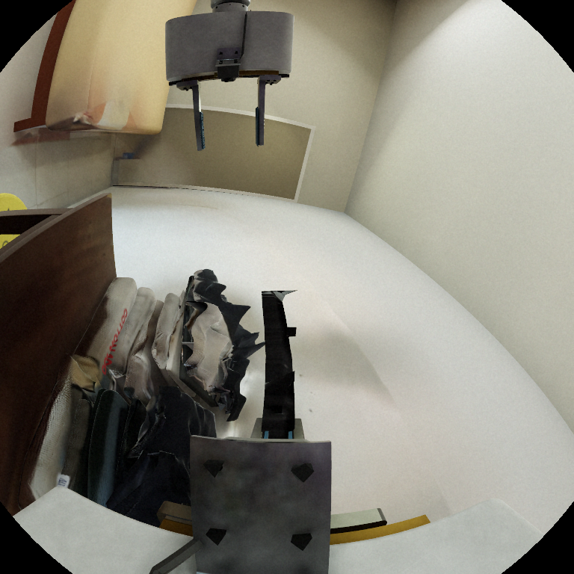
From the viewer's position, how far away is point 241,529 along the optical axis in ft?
0.099

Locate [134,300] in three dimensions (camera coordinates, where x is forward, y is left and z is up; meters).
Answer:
(0.430, 0.307, -0.026)

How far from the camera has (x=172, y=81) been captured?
217 mm

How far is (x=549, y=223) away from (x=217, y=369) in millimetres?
1482

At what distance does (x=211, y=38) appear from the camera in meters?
0.174

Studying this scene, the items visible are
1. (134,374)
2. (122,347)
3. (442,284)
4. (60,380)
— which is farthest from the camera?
(442,284)

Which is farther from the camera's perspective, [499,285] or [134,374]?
[499,285]

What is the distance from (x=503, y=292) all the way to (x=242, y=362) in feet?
4.358

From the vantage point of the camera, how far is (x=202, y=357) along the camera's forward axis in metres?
0.354

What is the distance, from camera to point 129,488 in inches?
6.41

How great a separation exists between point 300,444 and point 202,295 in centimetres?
44.7

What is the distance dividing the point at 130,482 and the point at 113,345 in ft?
0.760

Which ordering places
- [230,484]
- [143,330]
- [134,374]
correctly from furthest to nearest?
[143,330] > [134,374] > [230,484]

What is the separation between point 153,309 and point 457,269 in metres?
1.582

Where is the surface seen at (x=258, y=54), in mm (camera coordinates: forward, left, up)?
(200, 33, 278)

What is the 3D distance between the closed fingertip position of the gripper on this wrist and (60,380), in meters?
0.301

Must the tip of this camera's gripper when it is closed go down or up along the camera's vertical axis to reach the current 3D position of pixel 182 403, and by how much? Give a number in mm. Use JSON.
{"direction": "down", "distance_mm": 65}

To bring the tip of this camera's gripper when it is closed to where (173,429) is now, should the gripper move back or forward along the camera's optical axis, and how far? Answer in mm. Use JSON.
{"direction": "forward", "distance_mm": 111}

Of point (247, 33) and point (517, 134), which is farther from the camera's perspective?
point (517, 134)

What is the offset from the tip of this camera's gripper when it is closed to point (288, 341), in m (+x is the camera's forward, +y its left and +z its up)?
(0.047, -0.006, 0.050)

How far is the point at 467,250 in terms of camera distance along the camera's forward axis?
1.208m

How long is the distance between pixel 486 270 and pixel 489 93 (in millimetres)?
1175

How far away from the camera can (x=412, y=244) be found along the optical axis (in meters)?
1.692

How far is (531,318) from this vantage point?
2.536ft

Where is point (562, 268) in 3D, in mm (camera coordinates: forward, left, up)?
(614, -1261, 84)

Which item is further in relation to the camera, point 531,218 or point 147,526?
point 531,218

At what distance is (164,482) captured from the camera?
0.176 metres
